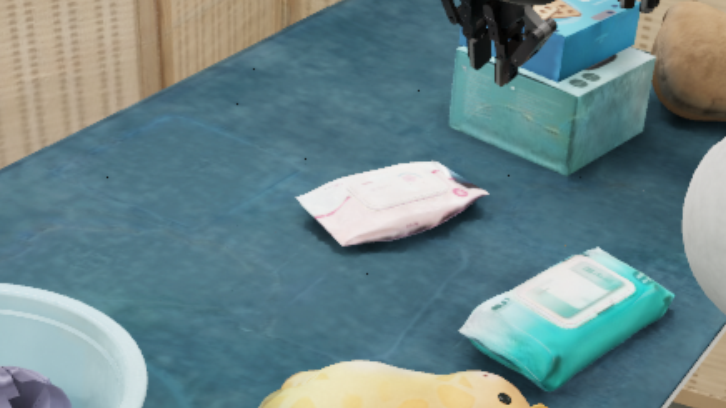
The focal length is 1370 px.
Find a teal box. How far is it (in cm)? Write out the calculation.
Position in the image: (532, 134)
Edge pixels: (450, 111), (646, 111)
Apparent size = 646 - 450 = 196 px
Physical size ≈ 22.6 cm
Distance = focal length * physical size / apparent size = 1370 * 22.6 / 196 = 158.0 cm
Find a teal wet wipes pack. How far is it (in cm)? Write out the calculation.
Position in the image: (560, 335)
Edge pixels: (539, 273), (597, 358)
Apparent size = sqrt((597 - 539)^2 + (358 - 273)^2) = 103 px
Physical size ≈ 9.5 cm
Distance = focal length * physical size / apparent size = 1370 * 9.5 / 103 = 126.4 cm
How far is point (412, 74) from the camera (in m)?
1.658
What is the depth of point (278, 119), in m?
1.518
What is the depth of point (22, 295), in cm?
102.7
